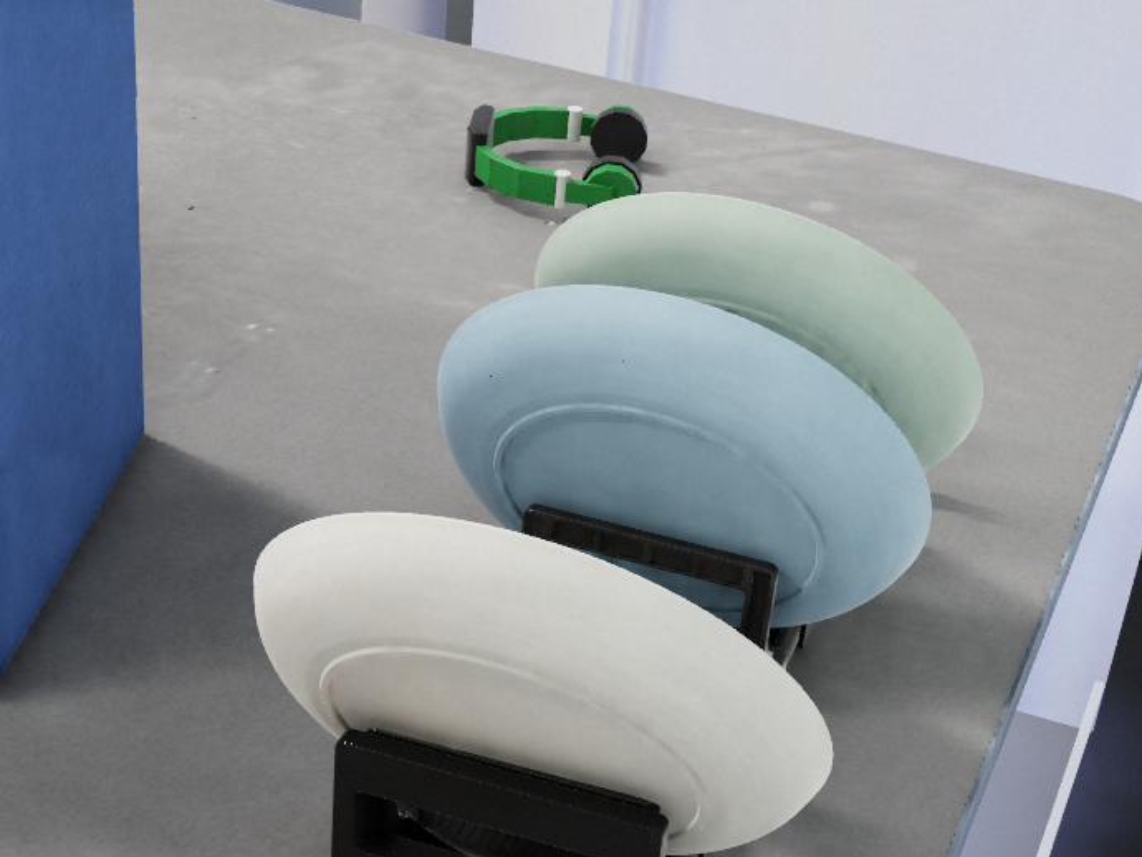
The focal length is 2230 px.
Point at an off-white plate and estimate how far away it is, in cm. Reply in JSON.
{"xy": [429, 596], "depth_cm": 64.6}
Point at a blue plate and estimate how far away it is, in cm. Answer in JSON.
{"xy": [586, 373], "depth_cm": 78.0}
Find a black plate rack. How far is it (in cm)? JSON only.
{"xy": [563, 841], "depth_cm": 71.4}
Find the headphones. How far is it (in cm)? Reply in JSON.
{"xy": [604, 182], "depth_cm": 125.7}
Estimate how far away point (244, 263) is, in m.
1.181
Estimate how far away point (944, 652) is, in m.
0.940
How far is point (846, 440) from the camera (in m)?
0.779
